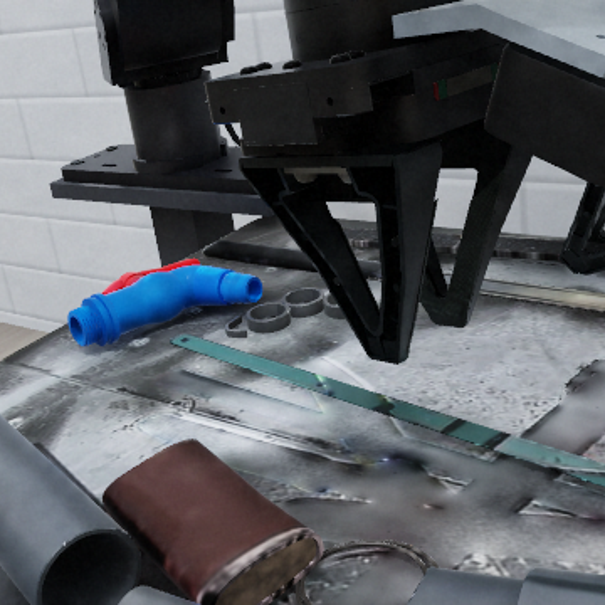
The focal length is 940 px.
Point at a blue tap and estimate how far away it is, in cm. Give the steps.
Location: (103, 310)
Endpoints: (69, 323), (240, 273)
Span in the image = √((240 - 69)² + (323 - 273)²) = 178 px
True span ≈ 8.9 cm
Distance from the camera = focal length · true span / span in the image = 940 · 8.9 / 178 = 47.0 cm
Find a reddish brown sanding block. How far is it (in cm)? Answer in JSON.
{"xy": [269, 553], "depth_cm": 27.1}
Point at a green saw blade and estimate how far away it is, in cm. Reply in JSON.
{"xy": [320, 382], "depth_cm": 39.2}
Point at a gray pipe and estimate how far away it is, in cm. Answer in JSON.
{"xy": [26, 505], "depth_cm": 28.7}
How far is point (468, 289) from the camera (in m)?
0.323
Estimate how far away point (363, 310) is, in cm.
31.3
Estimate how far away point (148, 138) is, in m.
0.647
